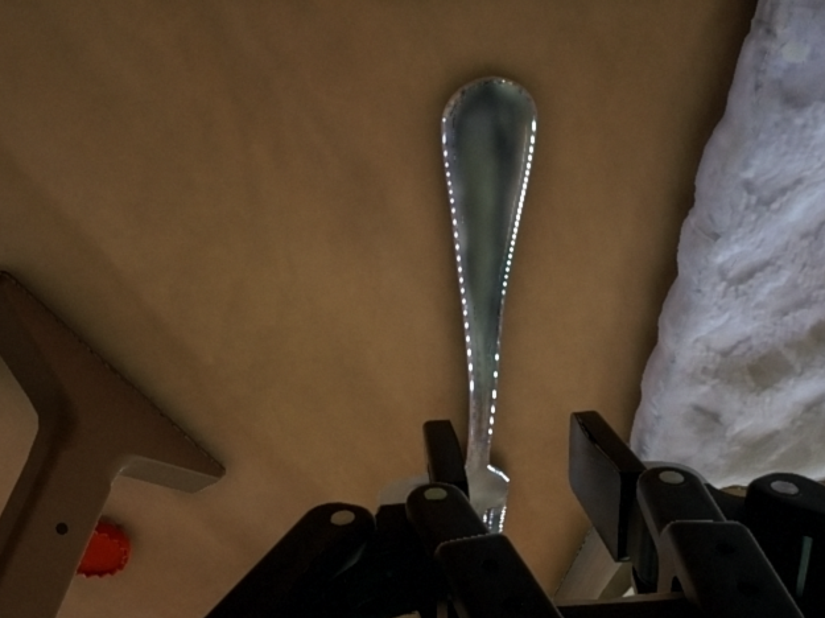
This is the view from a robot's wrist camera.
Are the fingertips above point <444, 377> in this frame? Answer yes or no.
No.

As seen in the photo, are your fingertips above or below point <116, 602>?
Above.

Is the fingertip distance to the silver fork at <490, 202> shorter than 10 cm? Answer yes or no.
Yes.

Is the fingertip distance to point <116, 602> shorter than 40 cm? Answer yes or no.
Yes.

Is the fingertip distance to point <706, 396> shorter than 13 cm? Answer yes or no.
Yes.

